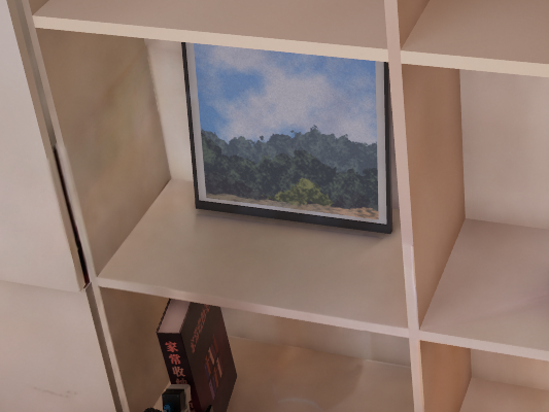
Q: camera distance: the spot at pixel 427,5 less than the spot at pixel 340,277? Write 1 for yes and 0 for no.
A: 1
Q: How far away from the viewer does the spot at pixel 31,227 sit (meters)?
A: 1.91m.
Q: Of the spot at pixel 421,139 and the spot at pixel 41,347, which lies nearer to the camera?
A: The spot at pixel 421,139.
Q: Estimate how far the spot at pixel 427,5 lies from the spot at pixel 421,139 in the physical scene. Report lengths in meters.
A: 0.18m.
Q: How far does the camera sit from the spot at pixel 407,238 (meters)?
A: 1.69m.
